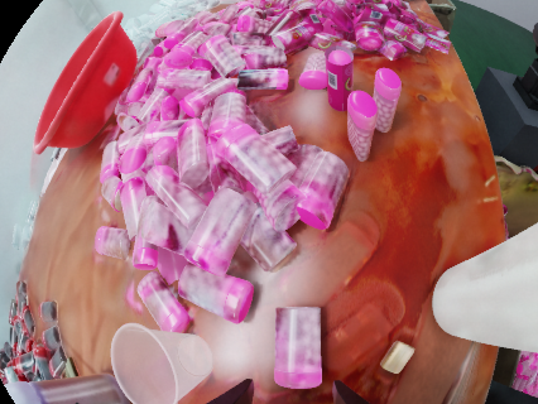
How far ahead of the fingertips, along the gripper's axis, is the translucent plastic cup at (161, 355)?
4.2 cm.
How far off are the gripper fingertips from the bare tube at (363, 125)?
19.0 cm.
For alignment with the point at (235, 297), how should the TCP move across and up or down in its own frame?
4.6 cm to the left, 3.6 cm up.
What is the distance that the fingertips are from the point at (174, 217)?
14.7 cm.
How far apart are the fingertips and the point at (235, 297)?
8.0 cm.
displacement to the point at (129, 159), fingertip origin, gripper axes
16.9 cm to the left, 15.5 cm up, 8.1 cm forward.
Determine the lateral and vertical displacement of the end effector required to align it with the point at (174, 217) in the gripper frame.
9.4 cm to the left, 9.8 cm up.
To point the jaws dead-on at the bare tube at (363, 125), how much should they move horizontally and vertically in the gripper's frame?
5.4 cm to the right, 17.0 cm up.
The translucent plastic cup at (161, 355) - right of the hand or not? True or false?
False.
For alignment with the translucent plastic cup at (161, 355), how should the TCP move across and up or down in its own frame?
12.2 cm to the left, 2.6 cm down.
